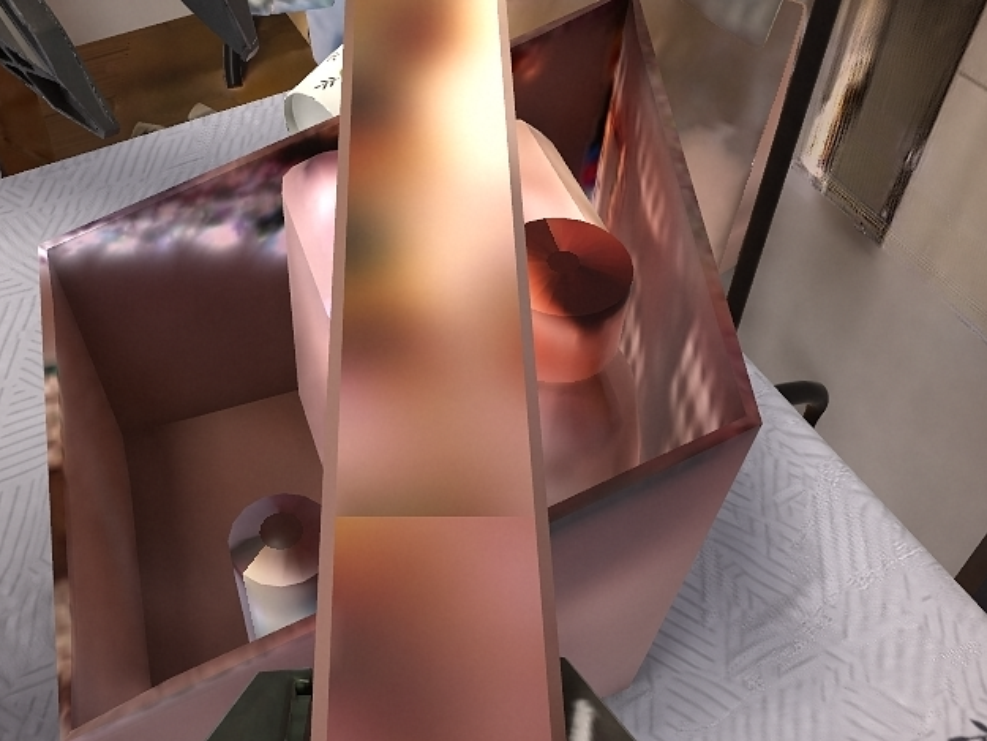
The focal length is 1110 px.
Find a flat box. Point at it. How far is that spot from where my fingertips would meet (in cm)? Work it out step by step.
Where the fingertips would meet: at (418, 685), depth ≈ 9.5 cm
Flat box: at (430, 639), depth ≈ 8.1 cm
Ahead = object depth - fingertip depth = 8.1 - 9.5 = -1.4 cm
Right of the fingertips ≈ 0.1 cm
Down from the fingertips ≈ -0.7 cm
Total distance = √(ahead² + right² + down²) = √((-1.4)² + 0.1² + (-0.7)²) = 1.6 cm
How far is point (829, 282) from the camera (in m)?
1.218
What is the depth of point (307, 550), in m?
0.303
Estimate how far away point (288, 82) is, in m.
1.875
